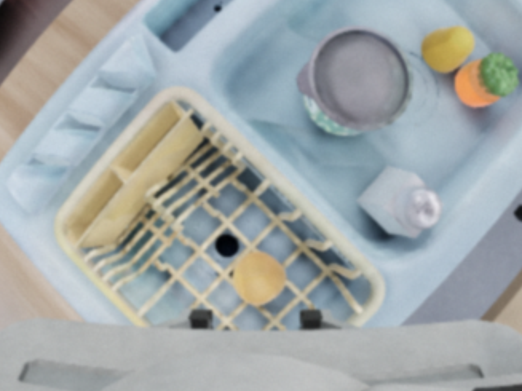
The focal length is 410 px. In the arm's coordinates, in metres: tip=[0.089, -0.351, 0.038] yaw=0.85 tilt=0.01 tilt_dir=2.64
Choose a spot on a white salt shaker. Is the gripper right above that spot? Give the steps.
White salt shaker: at (403, 213)
Spot straight below the gripper: (258, 293)
Error right in the image ≈ 0.082 m
Error up in the image ≈ 0.054 m
Image right, in the arm's axes = (cos(yaw), sin(yaw)) = (cos(0.85), sin(0.85)) = (0.660, 0.751)
Image up, in the arm's axes = (-sin(yaw), cos(yaw)) = (-0.751, 0.660)
Move = error right · image right + error up · image up = 0.082 · (0.660, 0.751) + 0.054 · (-0.751, 0.660) = (0.014, 0.097) m
Goal = tip + move = (0.089, -0.351) + (0.014, 0.097) = (0.103, -0.254) m
Length of the move = √(0.014² + 0.097²) = 0.098 m
Lined up (within 0.02 m)? 0.098 ≥ 0.02, so no
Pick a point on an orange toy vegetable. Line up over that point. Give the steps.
Orange toy vegetable: at (470, 83)
Spot straight below the gripper: (258, 293)
Error right in the image ≈ 0.151 m
Error up in the image ≈ 0.143 m
Image right, in the arm's axes = (cos(yaw), sin(yaw)) = (cos(0.85), sin(0.85)) = (0.660, 0.751)
Image up, in the arm's axes = (-sin(yaw), cos(yaw)) = (-0.751, 0.660)
Move = error right · image right + error up · image up = 0.151 · (0.660, 0.751) + 0.143 · (-0.751, 0.660) = (-0.008, 0.208) m
Goal = tip + move = (0.089, -0.351) + (-0.008, 0.208) = (0.081, -0.143) m
Length of the move = √((-0.008)² + 0.208²) = 0.208 m
Lined up before the move (within 0.02 m)? 0.208 ≥ 0.02, so no
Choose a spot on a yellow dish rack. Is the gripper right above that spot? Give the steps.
Yellow dish rack: at (125, 184)
Spot straight below the gripper: (258, 293)
Error right in the image ≈ -0.079 m
Error up in the image ≈ 0.069 m
Image right, in the arm's axes = (cos(yaw), sin(yaw)) = (cos(0.85), sin(0.85)) = (0.660, 0.751)
Image up, in the arm's axes = (-sin(yaw), cos(yaw)) = (-0.751, 0.660)
Move = error right · image right + error up · image up = -0.079 · (0.660, 0.751) + 0.069 · (-0.751, 0.660) = (-0.104, -0.014) m
Goal = tip + move = (0.089, -0.351) + (-0.104, -0.014) = (-0.015, -0.365) m
Length of the move = √((-0.104)² + (-0.014)²) = 0.105 m
Lined up (within 0.02 m)? 0.105 ≥ 0.02, so no
